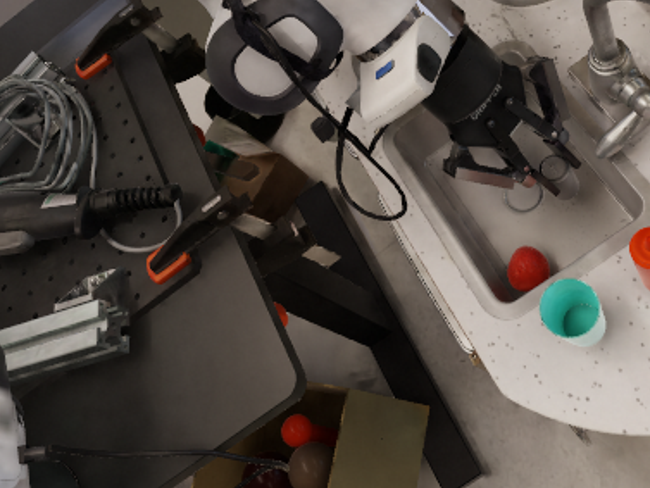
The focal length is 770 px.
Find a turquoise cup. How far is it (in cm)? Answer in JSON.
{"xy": [575, 311], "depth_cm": 66.5}
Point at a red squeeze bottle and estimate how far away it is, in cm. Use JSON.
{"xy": [647, 252], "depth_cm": 57.6}
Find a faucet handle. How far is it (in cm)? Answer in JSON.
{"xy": [649, 100], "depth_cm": 66.1}
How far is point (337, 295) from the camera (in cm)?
111.4
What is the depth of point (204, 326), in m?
0.639
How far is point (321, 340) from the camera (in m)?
1.369
